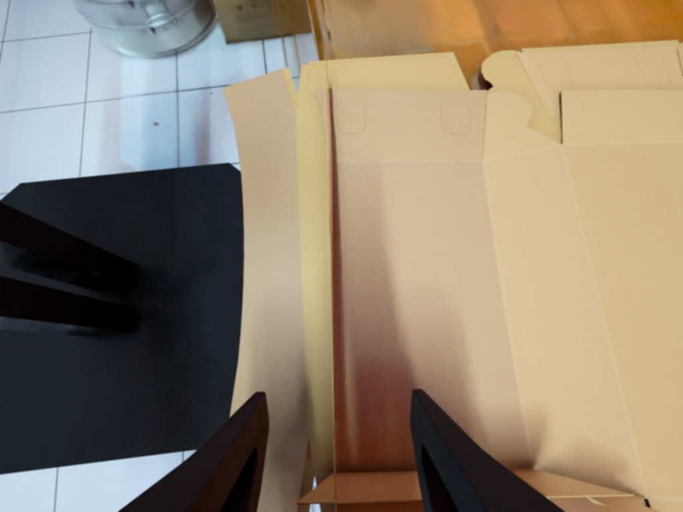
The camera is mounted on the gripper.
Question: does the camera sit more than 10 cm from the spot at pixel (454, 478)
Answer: no

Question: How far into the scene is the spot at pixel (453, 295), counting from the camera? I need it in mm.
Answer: 182 mm

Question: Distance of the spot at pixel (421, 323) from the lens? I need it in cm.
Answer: 17.8 cm

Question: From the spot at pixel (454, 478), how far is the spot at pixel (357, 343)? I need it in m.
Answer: 0.107 m

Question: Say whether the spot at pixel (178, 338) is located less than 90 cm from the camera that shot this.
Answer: yes

